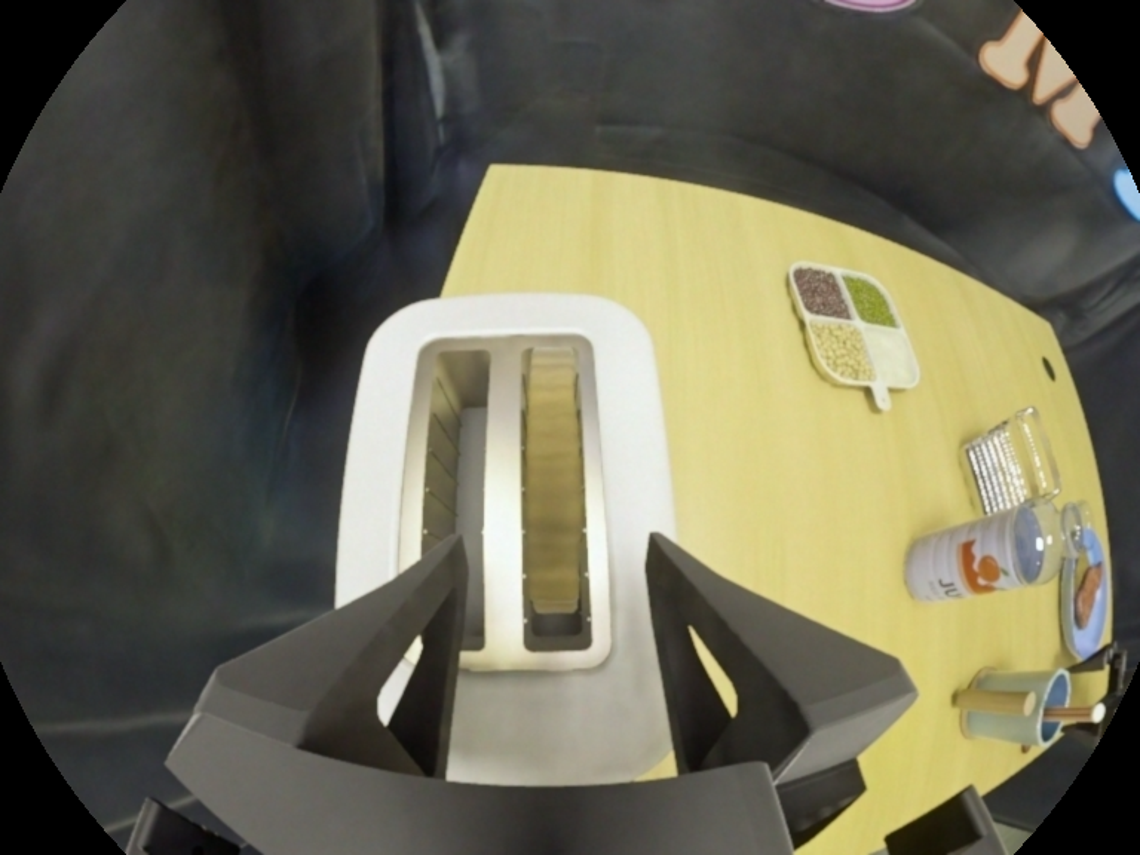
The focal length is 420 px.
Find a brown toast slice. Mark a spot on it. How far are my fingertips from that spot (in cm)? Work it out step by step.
Where the fingertips would meet: pixel (555, 552), depth ≈ 11.2 cm
Brown toast slice: pixel (561, 529), depth ≈ 10.8 cm
Ahead = object depth - fingertip depth = 10.8 - 11.2 = -0.4 cm
Right of the fingertips ≈ 0.2 cm
Down from the fingertips ≈ -0.8 cm
Straight-line distance = sqrt(ahead^2 + right^2 + down^2) = sqrt((-0.4)^2 + 0.2^2 + (-0.8)^2) = 0.9 cm
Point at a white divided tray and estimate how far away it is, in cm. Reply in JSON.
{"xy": [864, 330], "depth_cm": 39.3}
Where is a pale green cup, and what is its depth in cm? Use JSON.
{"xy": [967, 698], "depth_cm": 22.4}
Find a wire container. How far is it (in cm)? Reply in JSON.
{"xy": [986, 465], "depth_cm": 34.7}
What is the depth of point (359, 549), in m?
0.15
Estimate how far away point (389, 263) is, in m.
0.62
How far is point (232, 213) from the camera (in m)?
0.27
